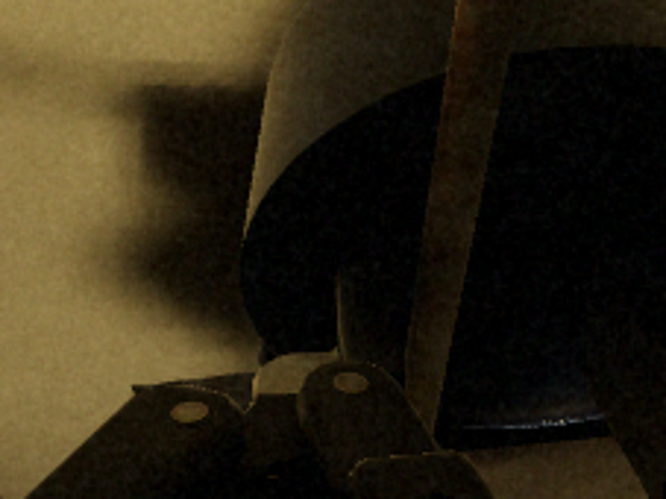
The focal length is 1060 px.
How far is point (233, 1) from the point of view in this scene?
0.204 metres

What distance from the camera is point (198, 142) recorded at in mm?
234

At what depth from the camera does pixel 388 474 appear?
3.88 inches

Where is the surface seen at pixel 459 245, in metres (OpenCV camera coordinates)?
(0.020, -0.001, 0.172)

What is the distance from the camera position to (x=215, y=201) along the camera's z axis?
0.818 ft

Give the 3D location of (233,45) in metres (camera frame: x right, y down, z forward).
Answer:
(-0.020, -0.041, 0.213)

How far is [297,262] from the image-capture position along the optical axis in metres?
0.223

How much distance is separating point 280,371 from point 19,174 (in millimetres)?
126

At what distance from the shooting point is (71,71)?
0.216 meters

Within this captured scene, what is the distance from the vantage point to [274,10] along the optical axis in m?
0.206

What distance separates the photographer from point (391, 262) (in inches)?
9.77

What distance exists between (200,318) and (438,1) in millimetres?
143

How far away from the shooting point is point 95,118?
0.745ft

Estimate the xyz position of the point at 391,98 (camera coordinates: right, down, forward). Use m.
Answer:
(0.009, -0.022, 0.157)
